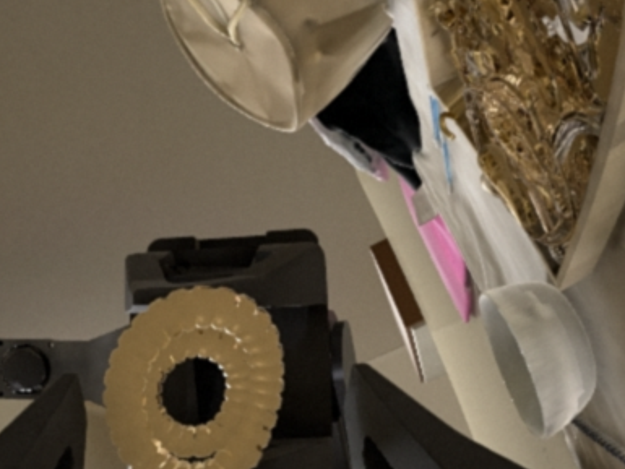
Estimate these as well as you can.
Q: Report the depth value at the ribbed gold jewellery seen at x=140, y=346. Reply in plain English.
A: 9.7 centimetres, roughly.
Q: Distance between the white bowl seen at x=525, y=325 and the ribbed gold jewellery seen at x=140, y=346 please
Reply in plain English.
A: Around 19.7 centimetres.
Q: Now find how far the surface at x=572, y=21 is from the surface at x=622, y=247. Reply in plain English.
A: roughly 9.4 centimetres
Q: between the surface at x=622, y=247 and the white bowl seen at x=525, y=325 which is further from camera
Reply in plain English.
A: It's the white bowl seen at x=525, y=325.
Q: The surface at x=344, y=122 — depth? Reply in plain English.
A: Roughly 47.8 centimetres.
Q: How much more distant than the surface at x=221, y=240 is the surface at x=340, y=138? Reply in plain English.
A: About 33.5 centimetres.
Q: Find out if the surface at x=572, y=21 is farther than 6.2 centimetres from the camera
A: Yes
